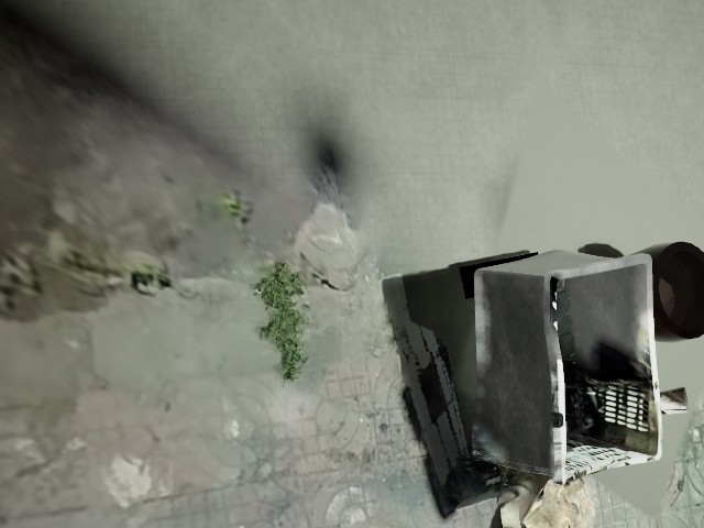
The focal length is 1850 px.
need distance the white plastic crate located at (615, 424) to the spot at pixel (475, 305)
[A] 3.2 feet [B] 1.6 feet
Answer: B
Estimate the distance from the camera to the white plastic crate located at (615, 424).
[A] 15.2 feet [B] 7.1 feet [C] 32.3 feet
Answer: A
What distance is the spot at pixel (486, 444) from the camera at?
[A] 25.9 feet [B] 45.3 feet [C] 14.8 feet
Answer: C
